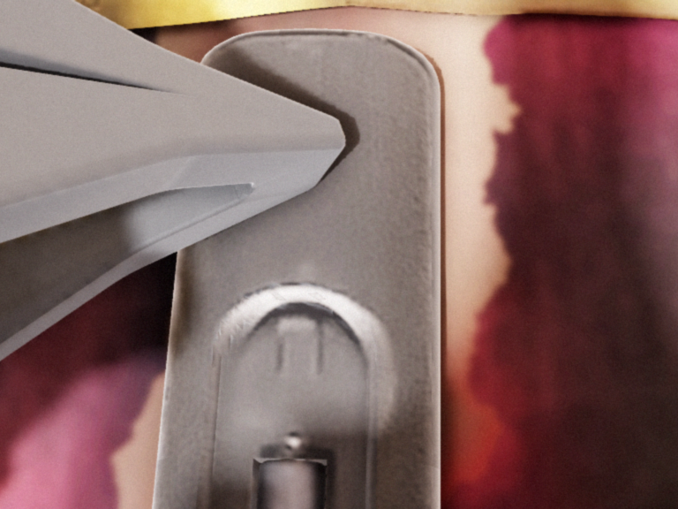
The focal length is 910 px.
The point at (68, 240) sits 13.1 cm from the camera.
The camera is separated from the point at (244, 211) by 14.0 cm.
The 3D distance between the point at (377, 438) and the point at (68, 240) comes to 5.3 cm.
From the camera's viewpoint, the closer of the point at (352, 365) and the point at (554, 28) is the point at (352, 365).
